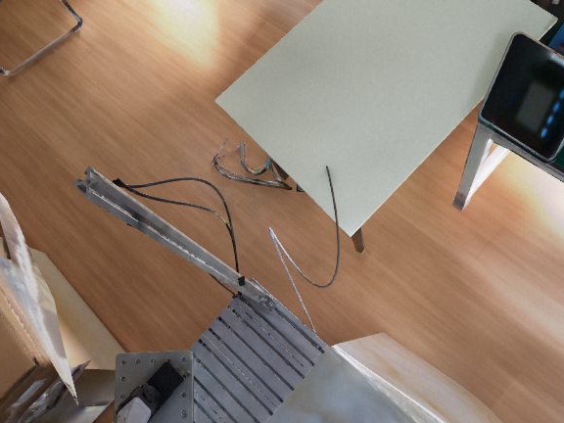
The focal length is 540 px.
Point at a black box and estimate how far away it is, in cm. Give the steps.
Pixel: (521, 111)
Endpoints: (510, 141), (557, 52)
Size in the image = sqrt((557 - 510)^2 + (141 - 52)^2) = 101 px
Physical size ≈ 26.6 cm
Distance = focal length * physical size / size in the image = 540 * 26.6 / 101 = 142.2 cm
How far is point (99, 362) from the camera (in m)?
1.99
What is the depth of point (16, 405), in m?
1.67
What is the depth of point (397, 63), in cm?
154.4
